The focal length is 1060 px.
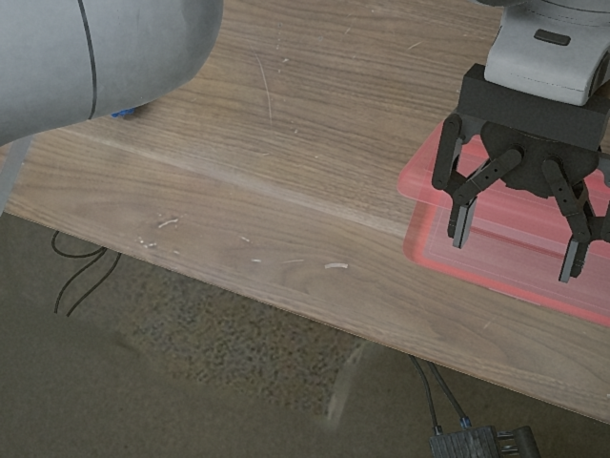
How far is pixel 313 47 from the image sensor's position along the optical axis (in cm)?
103.3

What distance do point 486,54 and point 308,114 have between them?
0.578 ft

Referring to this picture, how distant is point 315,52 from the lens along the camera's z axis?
1.031m

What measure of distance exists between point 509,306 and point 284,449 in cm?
100.5

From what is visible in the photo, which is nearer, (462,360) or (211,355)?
(462,360)

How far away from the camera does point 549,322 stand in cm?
91.7

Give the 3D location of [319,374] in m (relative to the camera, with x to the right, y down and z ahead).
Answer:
(0.026, 0.255, 1.867)

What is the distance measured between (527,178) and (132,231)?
446 millimetres

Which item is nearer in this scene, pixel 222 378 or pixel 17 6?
pixel 17 6

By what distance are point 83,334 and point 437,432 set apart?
83.7 centimetres

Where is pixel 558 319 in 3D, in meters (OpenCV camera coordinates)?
(0.218, 0.078, 0.916)

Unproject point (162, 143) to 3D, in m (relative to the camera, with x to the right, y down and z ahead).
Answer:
(-0.142, -0.085, 1.061)

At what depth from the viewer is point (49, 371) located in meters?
2.021

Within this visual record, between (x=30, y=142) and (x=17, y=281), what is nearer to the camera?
(x=30, y=142)

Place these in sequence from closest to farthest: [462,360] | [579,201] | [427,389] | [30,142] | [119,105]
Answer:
[119,105], [579,201], [462,360], [30,142], [427,389]

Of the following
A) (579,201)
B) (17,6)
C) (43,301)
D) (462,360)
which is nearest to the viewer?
(17,6)

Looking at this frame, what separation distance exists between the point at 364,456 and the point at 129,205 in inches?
35.66

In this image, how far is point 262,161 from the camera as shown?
1.025 meters

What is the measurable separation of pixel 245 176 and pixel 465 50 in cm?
24.0

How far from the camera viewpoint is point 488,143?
75.1cm

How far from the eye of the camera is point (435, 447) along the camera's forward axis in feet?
4.702

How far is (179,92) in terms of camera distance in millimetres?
1066

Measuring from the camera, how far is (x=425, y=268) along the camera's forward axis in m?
0.958
